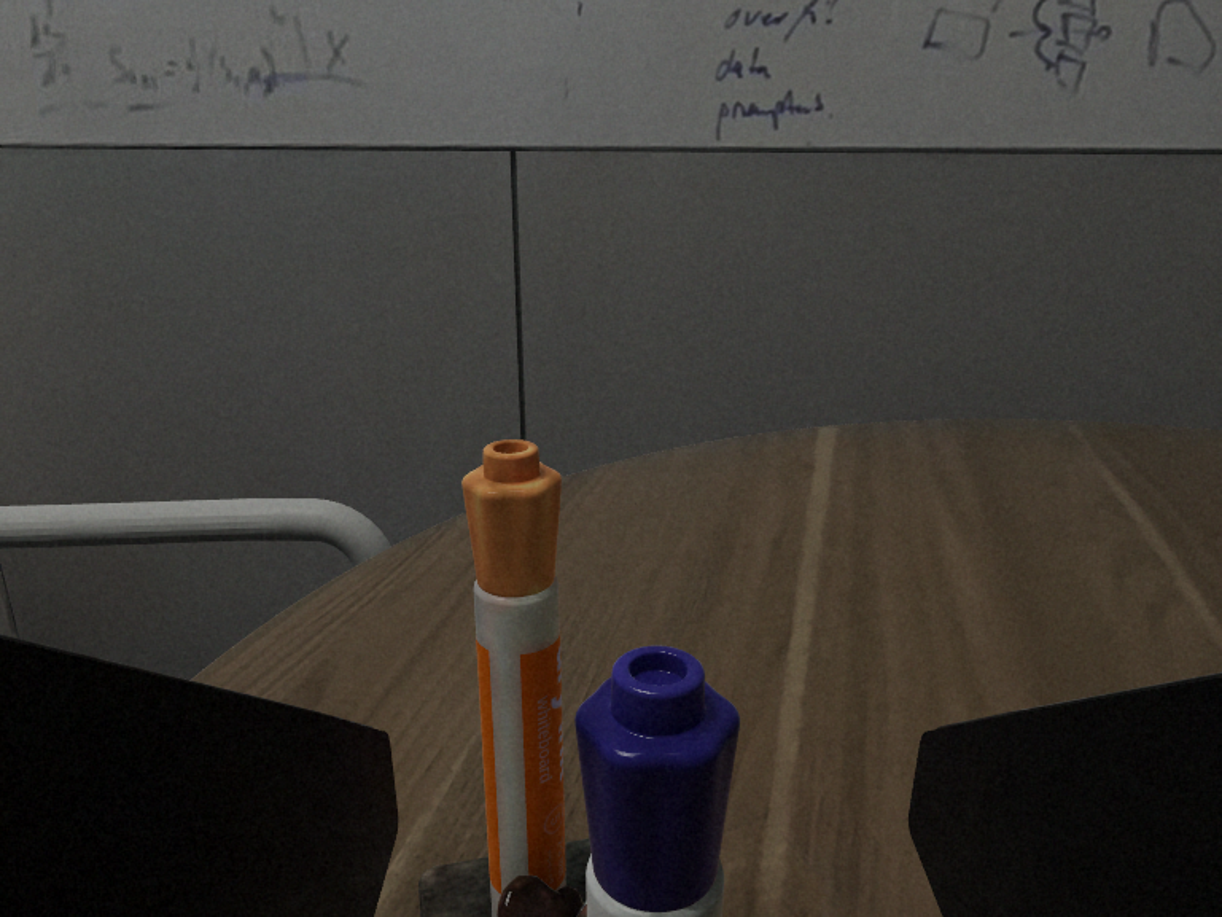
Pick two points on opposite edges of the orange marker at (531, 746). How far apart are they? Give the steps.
Physical size: about 1.7 cm
Opposite edges: (482, 748), (562, 745)
Size in pixels = sqrt((562 - 482)^2 + (748 - 745)^2) = 80 px
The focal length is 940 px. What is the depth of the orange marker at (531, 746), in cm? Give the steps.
Distance = focal length * physical size / size in pixels = 940 * 1.7 / 80 = 20.0 cm
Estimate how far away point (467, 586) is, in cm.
44.2
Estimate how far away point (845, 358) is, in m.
1.034
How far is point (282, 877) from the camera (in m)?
0.061
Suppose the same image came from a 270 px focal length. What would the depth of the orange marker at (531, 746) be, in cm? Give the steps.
Distance = focal length * physical size / size in pixels = 270 * 1.7 / 80 = 5.7 cm
